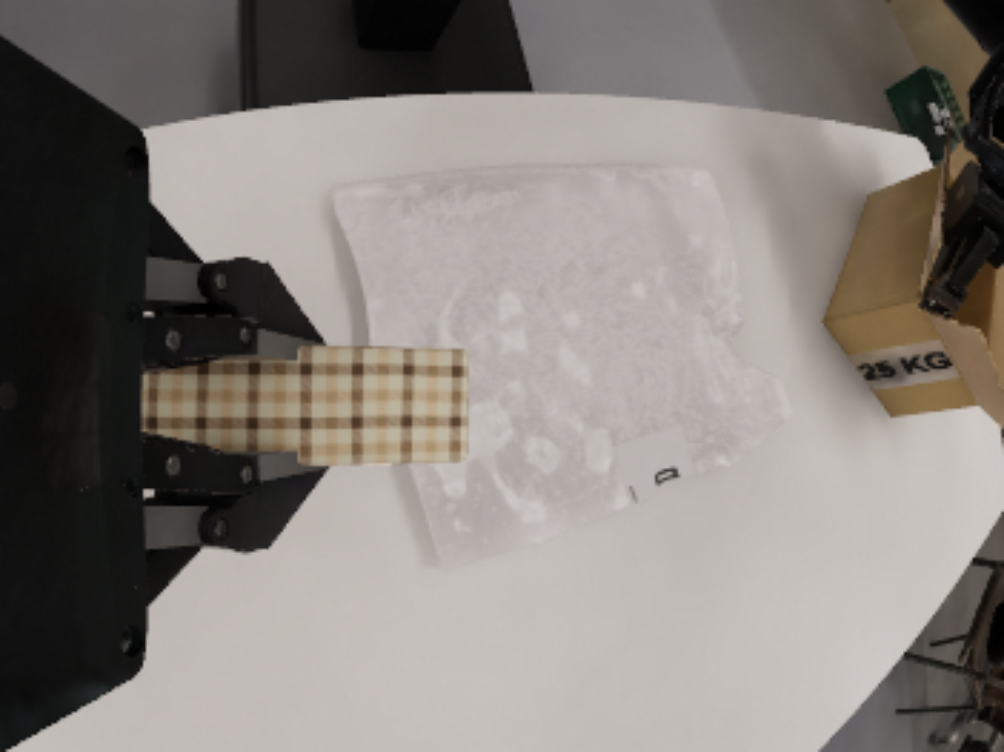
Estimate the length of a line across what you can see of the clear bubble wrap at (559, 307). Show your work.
True size: about 21.0 cm
Endpoints: (514, 166), (623, 508)
Apparent size = sqrt((623 - 514)^2 + (508 - 166)^2) = 359 px
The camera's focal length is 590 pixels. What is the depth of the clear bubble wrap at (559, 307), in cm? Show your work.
Depth = focal length * true size / apparent size = 590 * 21.0 / 359 = 34.5 cm
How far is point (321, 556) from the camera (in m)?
0.262
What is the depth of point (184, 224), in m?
0.246
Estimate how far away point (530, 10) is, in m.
1.412
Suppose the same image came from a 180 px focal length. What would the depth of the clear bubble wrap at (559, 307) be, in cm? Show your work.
Depth = focal length * true size / apparent size = 180 * 21.0 / 359 = 10.5 cm
